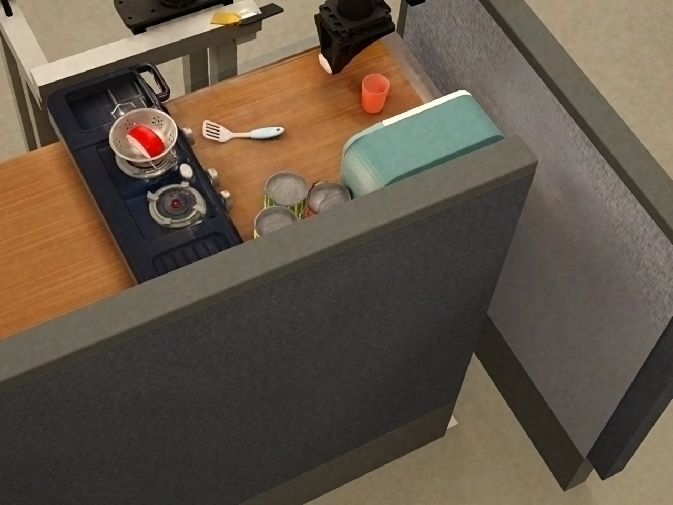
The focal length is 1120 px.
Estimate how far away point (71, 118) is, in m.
1.676
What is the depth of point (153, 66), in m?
1.746
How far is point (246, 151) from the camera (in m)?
1.721
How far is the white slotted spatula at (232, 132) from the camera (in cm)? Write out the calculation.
Actual size ≈ 10.7 cm
Opposite edges: (202, 129), (272, 136)
Size in the image = √((272 − 202)² + (136 − 129)²) = 70 px
Depth = focal length × actual size ÷ size in the image = 1120 × 10.7 ÷ 70 = 171.2 cm
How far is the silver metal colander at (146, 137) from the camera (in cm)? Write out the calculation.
Actual size ≈ 9.8 cm
Opposite edges: (111, 127), (173, 145)
Size in the image = √((173 − 111)² + (145 − 127)²) = 65 px
Depth = focal length × actual size ÷ size in the image = 1120 × 9.8 ÷ 65 = 168.9 cm
